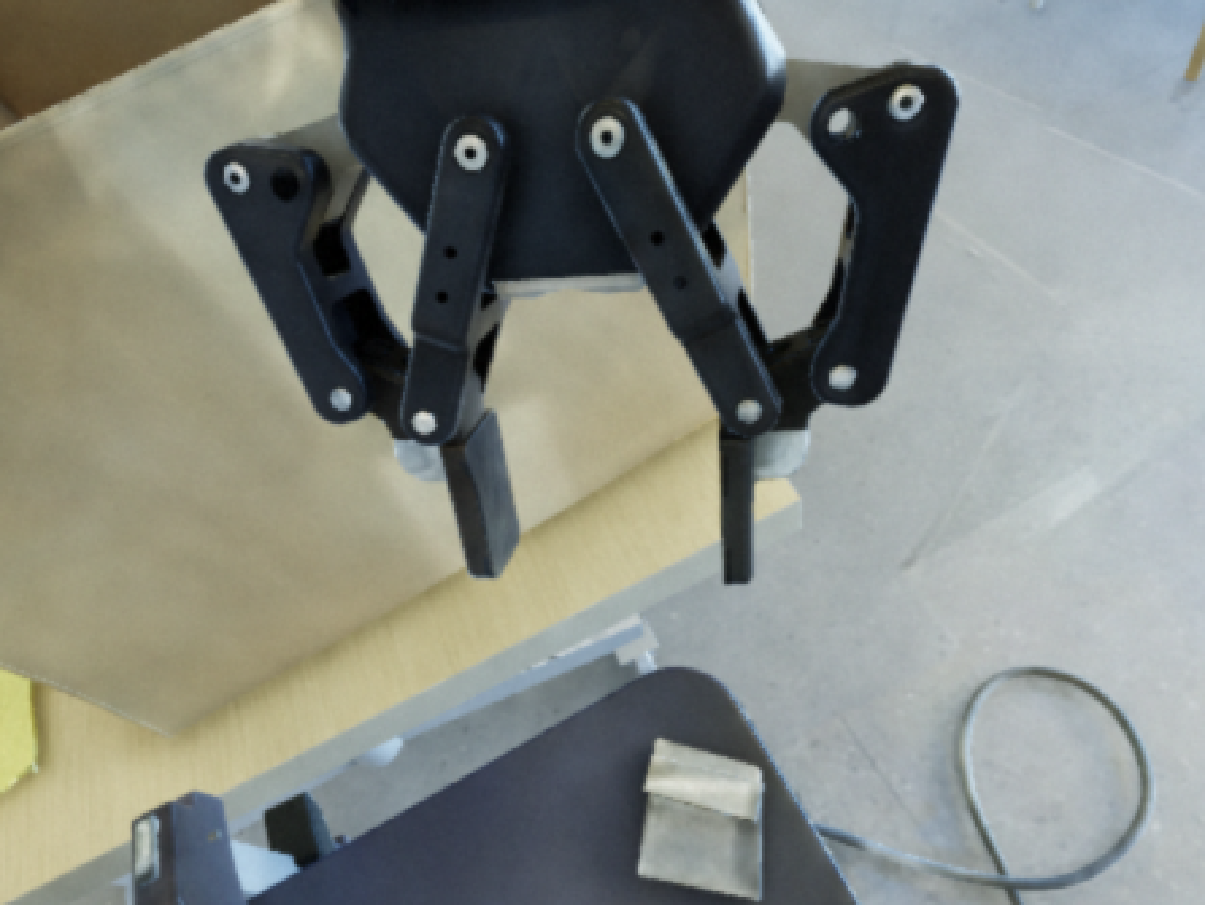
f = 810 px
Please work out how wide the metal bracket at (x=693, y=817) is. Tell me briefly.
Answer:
Approximately 37 mm.
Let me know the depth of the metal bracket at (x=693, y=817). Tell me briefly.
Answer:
Around 263 mm.
